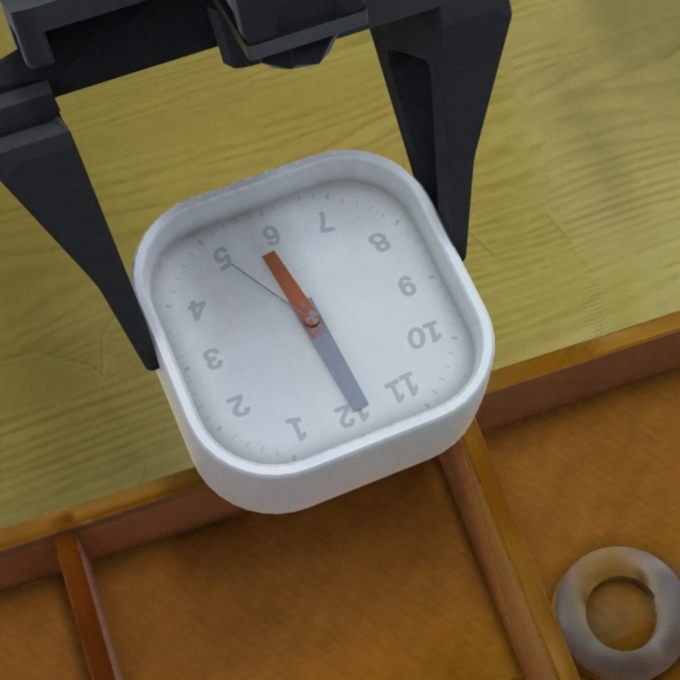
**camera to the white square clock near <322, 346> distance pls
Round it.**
15 in

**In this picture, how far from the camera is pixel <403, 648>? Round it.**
18 in

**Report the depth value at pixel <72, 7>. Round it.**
13 in

